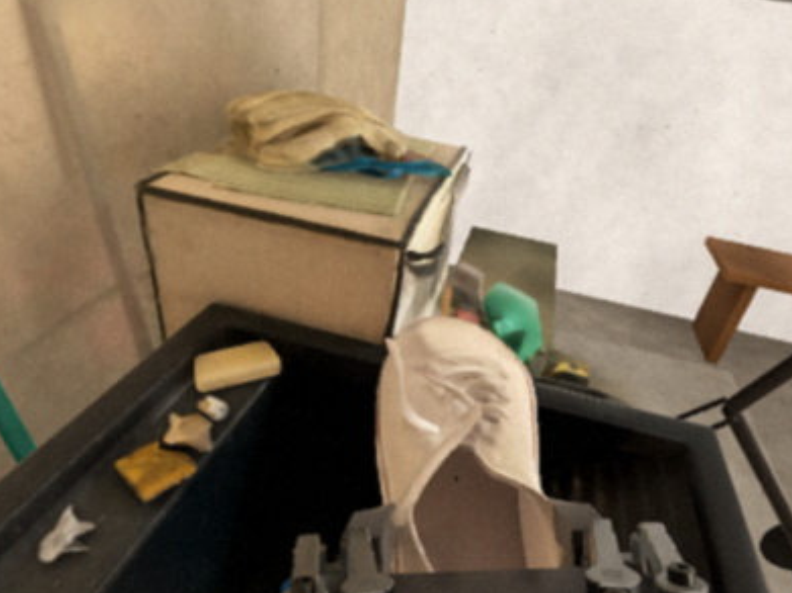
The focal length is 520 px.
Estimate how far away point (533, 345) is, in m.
1.370
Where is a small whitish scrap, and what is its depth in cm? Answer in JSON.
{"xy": [53, 541], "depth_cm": 39.6}
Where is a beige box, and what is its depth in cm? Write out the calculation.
Position in the image: (256, 260)
Edge pixels: (150, 272), (451, 239)
Size in pixels = sqrt((451 - 150)^2 + (272 - 239)^2) = 303 px
Physical size ≈ 37.5 cm
Distance from the camera = focal length * physical size / size in pixels = 520 * 37.5 / 303 = 64.4 cm
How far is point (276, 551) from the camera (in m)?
0.690
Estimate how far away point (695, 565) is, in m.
0.461
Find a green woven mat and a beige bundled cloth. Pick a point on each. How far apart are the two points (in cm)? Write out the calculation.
Green woven mat: at (310, 187), depth ≈ 65.1 cm
Beige bundled cloth: at (292, 120), depth ≈ 63.2 cm
Offset in the image plane ≈ 7.8 cm
Depth offset = 65.1 - 63.2 = 1.9 cm
Total distance = sqrt(offset in the image plane^2 + depth offset^2) = sqrt(7.8^2 + 1.9^2) = 8.0 cm
